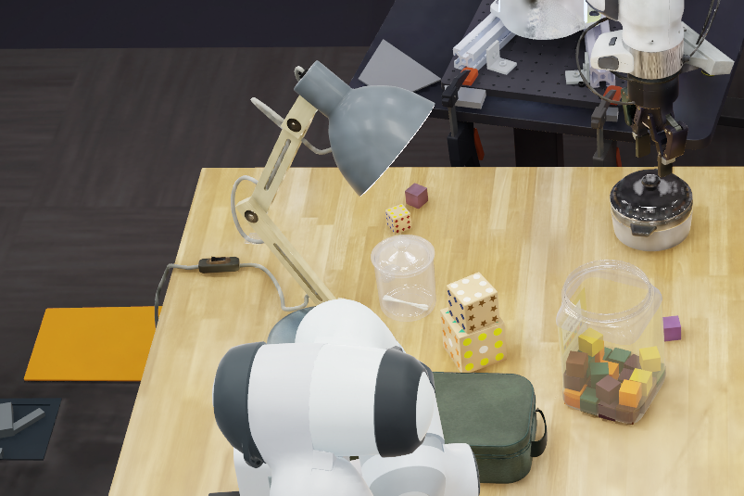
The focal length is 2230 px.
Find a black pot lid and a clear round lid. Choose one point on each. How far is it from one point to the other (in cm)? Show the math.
Black pot lid: pixel (662, 197), depth ~ 334.4 cm
Clear round lid: pixel (404, 262), depth ~ 322.3 cm
Gap in the image plane ~ 39.7 cm
Depth gap = 334.4 - 322.3 = 12.1 cm
Distance = sqrt(gap in the image plane**2 + depth gap**2) = sqrt(39.7**2 + 12.1**2) = 41.5 cm
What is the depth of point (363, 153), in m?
2.858
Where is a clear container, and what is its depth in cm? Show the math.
Location: (394, 303)
Opposite edges: (379, 296), (435, 289)
Span in the image = sqrt((435 - 379)**2 + (296 - 289)**2) = 56 px
True span ~ 8.3 cm
Distance from the camera = focal length * true span / span in the image = 2230 * 8.3 / 56 = 330.5 cm
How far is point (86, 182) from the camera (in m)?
4.853
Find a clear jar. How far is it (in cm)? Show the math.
Location: (613, 296)
Opposite edges: (606, 259), (614, 418)
Span in the image = sqrt((614 - 606)**2 + (418 - 259)**2) = 159 px
True span ~ 22.0 cm
Distance from the camera = focal length * true span / span in the image = 2230 * 22.0 / 159 = 308.6 cm
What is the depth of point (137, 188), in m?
4.823
